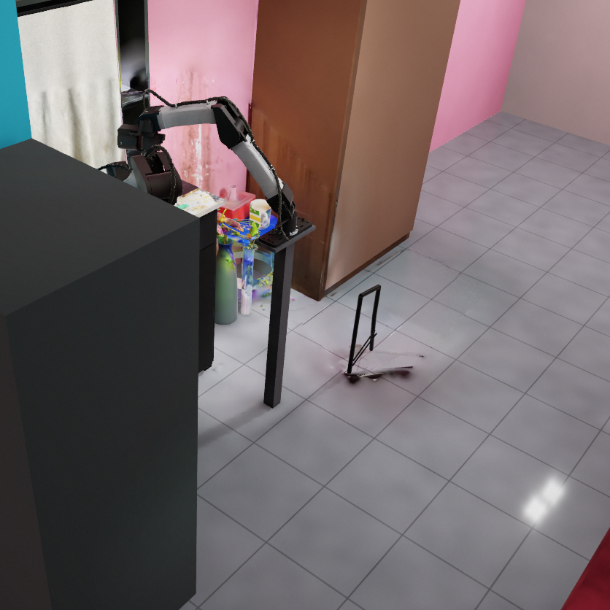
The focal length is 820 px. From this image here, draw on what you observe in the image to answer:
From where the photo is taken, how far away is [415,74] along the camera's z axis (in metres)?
3.411

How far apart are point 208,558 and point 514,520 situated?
3.255 feet

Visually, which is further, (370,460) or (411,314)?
(411,314)

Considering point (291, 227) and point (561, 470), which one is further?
point (561, 470)

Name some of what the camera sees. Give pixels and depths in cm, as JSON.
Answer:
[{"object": "flowers", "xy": [220, 218], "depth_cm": 308.5}]

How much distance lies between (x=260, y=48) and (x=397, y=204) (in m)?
0.986

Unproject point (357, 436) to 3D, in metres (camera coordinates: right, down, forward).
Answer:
(0.187, 0.467, 2.919)

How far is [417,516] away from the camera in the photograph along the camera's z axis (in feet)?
8.669

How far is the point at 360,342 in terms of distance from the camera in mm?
3374

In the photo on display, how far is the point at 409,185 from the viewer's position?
3.824m

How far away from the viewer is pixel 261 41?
3.219m

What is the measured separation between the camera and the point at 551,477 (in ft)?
9.305

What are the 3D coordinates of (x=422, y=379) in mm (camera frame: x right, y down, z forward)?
(459, 289, 3215)

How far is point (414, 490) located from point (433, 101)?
5.863 ft

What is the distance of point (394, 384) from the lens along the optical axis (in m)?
3.171

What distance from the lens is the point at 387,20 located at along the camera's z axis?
3.056 meters

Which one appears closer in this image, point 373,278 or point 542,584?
point 542,584

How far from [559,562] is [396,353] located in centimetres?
107.4
